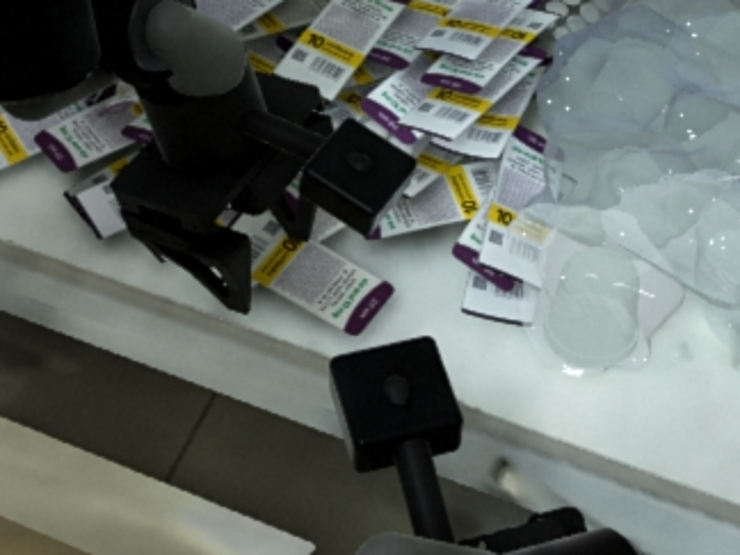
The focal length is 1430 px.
Q: What's the distance to pixel 325,524 from the camera position in inches?
A: 34.6 in
Q: What's the distance to the beige cardboard box at 26,521 from the camera position in inches?
A: 30.8 in
Q: What's the distance to pixel 188,553 from the camera position in inches?
A: 31.2 in
Q: What's the distance to pixel 291,286 from the camera position in inches?
A: 31.7 in
Q: What's the distance to pixel 39,149 from the camera position in inches?
A: 34.4 in
Q: What's the distance to pixel 391,455 from the camera position in inches?
A: 20.7 in
Q: Pixel 92,208 is how far from the camera in inches?
A: 33.0 in
